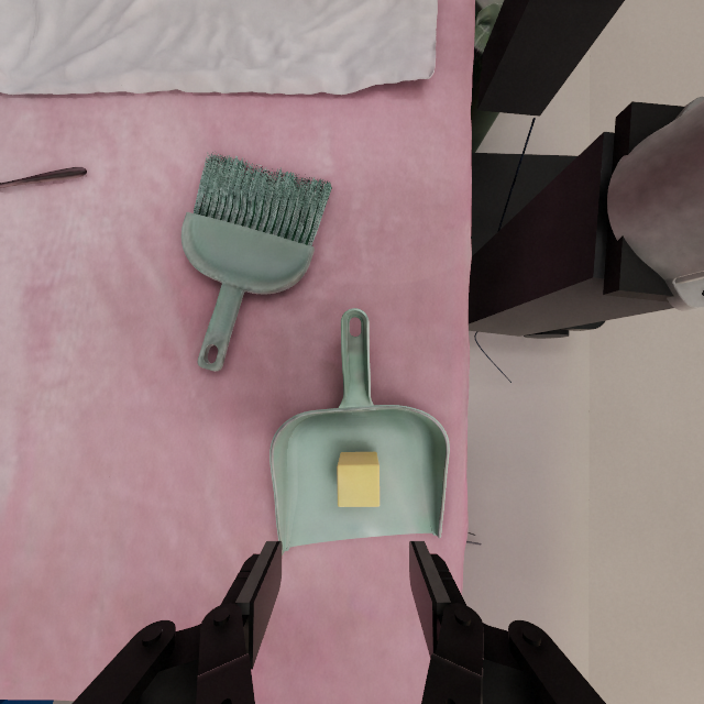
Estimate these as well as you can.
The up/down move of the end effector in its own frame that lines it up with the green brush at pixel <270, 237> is 21 cm up.
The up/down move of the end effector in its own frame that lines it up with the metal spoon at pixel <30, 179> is 27 cm up.
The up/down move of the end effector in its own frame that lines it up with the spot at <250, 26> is 42 cm up.
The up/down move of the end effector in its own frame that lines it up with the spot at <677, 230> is 20 cm up.
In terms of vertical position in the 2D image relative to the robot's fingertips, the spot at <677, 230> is further up.
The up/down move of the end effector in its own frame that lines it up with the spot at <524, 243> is 26 cm up.
